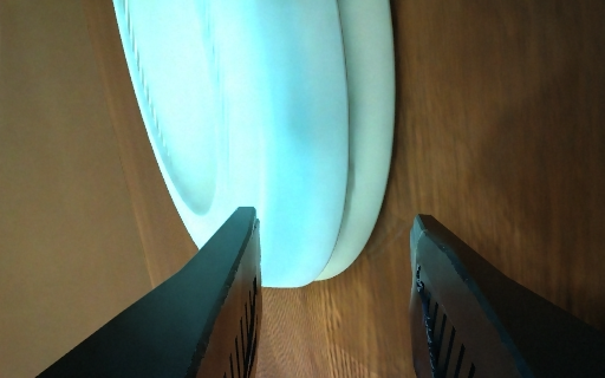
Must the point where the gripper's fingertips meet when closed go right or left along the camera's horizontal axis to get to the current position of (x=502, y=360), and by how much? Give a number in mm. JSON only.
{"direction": "right", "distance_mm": 17}

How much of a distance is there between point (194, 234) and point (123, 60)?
21.4 cm

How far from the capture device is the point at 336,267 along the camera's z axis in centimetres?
19.5

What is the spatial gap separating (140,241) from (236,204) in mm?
402

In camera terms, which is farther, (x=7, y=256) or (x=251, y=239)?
(x=7, y=256)

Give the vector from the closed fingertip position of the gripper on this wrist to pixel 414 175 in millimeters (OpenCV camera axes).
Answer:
(20, -12, 23)

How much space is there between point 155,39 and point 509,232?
0.142m

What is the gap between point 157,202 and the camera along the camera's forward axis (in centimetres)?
44.3

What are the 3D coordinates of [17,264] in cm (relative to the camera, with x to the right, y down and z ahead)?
(-23.1, 6.1, 51.9)

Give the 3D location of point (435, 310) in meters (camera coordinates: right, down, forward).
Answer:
(0.023, 0.021, 0.112)

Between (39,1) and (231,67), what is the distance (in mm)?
407

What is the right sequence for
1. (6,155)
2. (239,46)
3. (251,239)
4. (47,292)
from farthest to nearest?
(47,292) → (6,155) → (239,46) → (251,239)

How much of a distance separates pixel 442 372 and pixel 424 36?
0.070 meters

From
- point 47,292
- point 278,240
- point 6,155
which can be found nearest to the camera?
point 278,240

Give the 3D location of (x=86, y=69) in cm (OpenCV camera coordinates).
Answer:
(-17.4, -9.7, 51.6)

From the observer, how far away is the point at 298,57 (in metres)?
0.141

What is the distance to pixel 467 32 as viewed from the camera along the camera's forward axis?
125 millimetres

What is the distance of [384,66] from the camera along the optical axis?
0.481 feet

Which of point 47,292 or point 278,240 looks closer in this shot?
point 278,240

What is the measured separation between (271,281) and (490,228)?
0.085 metres

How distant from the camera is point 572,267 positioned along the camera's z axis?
0.117 m

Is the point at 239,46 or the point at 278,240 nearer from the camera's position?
the point at 239,46

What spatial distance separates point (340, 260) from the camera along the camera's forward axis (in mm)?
190

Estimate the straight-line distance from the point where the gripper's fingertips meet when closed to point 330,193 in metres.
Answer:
0.029

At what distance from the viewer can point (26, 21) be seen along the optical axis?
491 millimetres

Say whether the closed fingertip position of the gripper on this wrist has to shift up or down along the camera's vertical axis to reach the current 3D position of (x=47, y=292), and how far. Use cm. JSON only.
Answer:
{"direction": "down", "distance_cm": 7.7}

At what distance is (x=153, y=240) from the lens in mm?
498
